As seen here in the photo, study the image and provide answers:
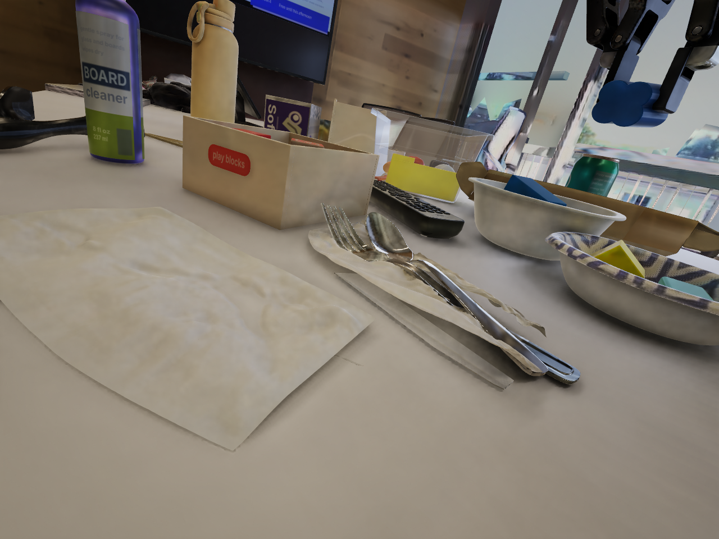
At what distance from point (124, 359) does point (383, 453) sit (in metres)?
0.087

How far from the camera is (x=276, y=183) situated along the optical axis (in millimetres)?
253

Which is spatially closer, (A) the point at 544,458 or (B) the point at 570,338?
(A) the point at 544,458

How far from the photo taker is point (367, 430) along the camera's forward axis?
10.5cm

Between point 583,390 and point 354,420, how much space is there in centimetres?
10.9

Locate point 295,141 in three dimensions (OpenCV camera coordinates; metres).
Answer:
(-0.057, -0.113, 0.298)

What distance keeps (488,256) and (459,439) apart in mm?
238

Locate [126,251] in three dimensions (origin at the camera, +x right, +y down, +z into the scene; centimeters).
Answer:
(-11.7, -0.9, 16.9)

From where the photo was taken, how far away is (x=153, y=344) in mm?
114

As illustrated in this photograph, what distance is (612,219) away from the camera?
0.298 meters

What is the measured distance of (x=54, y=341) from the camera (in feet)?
0.363

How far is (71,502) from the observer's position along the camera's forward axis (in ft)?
0.236

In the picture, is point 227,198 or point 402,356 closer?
point 402,356

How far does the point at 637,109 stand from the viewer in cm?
23.7

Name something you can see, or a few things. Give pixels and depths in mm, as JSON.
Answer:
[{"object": "blue clover block", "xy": [639, 100], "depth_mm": 235}, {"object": "white bowl", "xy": [499, 223], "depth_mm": 336}, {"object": "spray bottle", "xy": [115, 110], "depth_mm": 331}, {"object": "cream paper towel", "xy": [127, 298], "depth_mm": 130}, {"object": "yellow water bottle", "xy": [206, 91], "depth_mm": 692}]

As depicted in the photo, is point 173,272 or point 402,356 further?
point 173,272

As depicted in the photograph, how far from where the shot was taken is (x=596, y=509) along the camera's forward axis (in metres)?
0.096

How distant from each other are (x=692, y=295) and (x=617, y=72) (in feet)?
0.583
